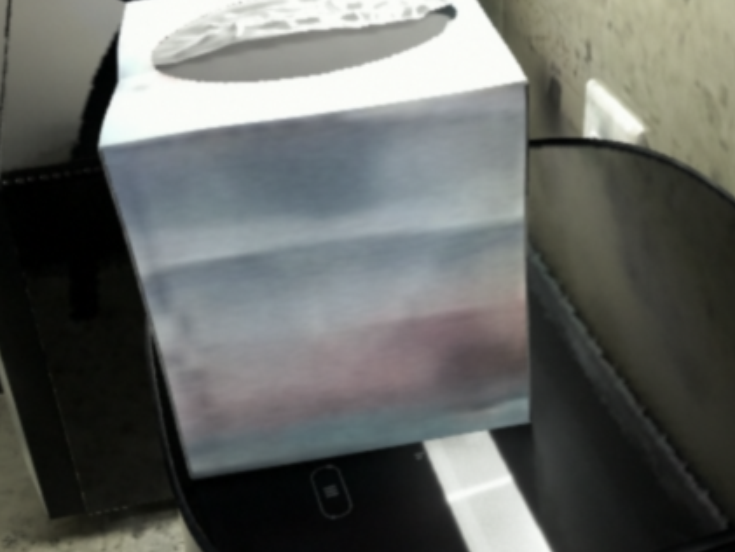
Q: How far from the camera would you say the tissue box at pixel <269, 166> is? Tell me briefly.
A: Maybe 30.9 cm.
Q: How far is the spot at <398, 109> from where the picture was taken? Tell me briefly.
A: Maybe 30.4 cm.
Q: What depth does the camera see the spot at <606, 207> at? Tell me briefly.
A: 48.2 cm.
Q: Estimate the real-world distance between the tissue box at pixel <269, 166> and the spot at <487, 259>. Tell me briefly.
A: Roughly 7.5 cm in a straight line.
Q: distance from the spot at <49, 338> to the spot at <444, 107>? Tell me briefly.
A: Roughly 40.1 cm in a straight line.
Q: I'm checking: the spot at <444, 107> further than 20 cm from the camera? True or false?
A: true
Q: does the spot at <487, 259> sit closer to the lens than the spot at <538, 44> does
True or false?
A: true
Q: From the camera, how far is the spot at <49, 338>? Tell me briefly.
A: About 63.9 cm from the camera.
